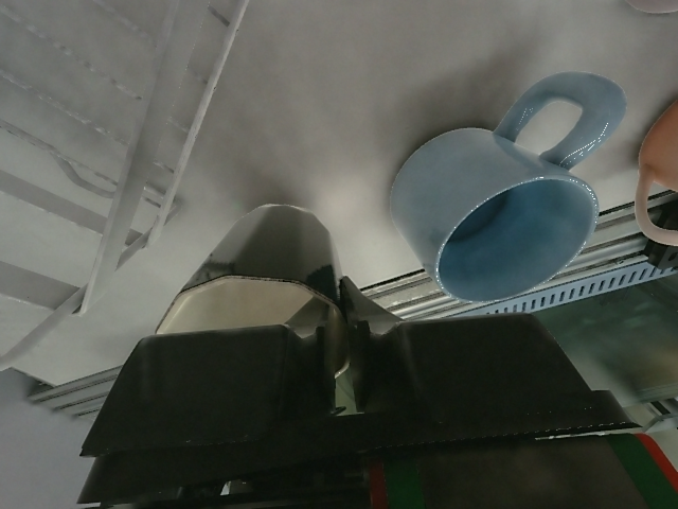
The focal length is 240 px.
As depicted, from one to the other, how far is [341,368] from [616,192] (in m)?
0.30

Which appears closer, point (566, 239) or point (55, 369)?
point (566, 239)

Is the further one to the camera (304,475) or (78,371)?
(78,371)

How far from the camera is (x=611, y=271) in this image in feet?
0.92

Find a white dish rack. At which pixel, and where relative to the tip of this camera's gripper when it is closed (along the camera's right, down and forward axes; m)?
[188,18], offset (-0.036, -0.072, -0.082)

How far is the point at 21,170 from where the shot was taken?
0.18 meters

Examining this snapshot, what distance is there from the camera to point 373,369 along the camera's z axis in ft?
0.18

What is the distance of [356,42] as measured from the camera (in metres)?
0.15

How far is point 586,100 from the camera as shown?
114 millimetres

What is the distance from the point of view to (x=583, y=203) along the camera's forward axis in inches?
5.22

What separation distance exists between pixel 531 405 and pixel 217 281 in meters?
0.09

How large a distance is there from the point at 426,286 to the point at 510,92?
0.18 metres

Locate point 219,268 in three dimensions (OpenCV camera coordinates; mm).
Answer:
(-45, 5, 92)

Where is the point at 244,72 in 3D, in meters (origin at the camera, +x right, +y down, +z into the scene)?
(-0.060, -0.115, 0.152)

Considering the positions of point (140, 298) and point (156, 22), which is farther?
point (140, 298)

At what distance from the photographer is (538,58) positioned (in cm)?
15.8

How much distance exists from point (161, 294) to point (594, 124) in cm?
35.5

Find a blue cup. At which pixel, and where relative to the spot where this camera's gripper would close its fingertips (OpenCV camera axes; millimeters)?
(470,179), offset (72, -53, -13)

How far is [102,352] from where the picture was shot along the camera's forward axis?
30.9 centimetres
